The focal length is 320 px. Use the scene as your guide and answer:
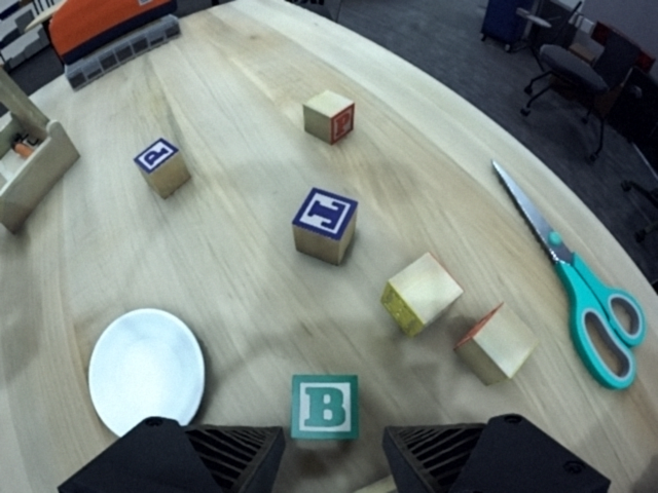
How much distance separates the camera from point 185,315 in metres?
0.180

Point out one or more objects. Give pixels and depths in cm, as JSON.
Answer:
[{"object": "wooden block", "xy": [324, 418], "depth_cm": 12.6}, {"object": "clear plastic organizer case", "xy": [122, 49], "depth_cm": 35.7}, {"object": "small plate", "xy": [141, 356], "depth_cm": 16.2}, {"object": "teal scissors", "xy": [589, 298], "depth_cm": 17.1}]

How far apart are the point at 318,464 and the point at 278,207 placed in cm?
16.3

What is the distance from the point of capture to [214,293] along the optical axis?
18.8 centimetres

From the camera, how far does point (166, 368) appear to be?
159mm

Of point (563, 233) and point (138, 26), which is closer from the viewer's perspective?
point (563, 233)

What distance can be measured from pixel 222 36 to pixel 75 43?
0.785ft

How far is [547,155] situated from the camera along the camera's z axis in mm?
1500

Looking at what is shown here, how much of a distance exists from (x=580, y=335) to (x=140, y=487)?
229 millimetres

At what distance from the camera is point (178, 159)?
0.216m

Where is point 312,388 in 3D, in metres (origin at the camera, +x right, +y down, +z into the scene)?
(-0.007, 0.062, 0.132)

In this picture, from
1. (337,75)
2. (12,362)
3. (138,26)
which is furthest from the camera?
(138,26)

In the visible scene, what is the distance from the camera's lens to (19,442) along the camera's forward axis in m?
0.122

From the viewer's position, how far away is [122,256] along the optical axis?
7.91 inches

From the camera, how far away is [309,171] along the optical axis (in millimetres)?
239

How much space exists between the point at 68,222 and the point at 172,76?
0.737 ft

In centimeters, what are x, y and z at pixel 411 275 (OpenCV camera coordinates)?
(4.2, 1.5, 16.1)
